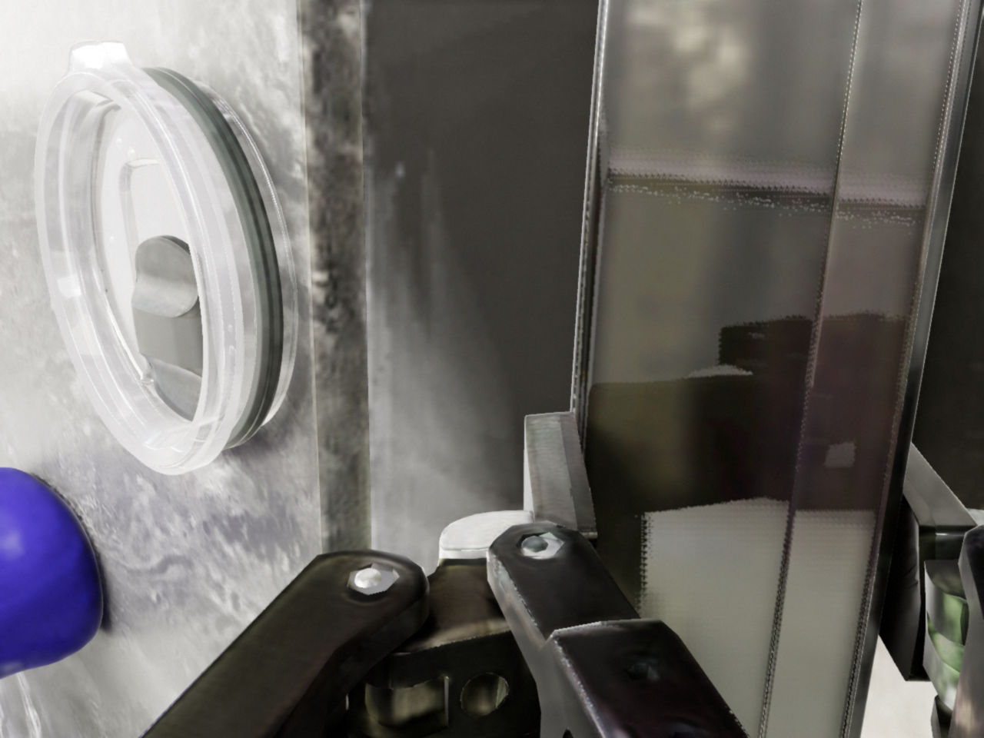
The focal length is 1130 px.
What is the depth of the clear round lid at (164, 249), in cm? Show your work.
Real span ≈ 8.4 cm
Opposite edges: (112, 39), (216, 455)
Apparent span = sqrt((216 - 112)^2 + (455 - 39)^2) = 429 px
Distance = focal length * real span / apparent span = 1130 * 8.4 / 429 = 22.1 cm
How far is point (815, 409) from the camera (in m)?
0.149
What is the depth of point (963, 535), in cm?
13.4
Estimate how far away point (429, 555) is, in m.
0.261
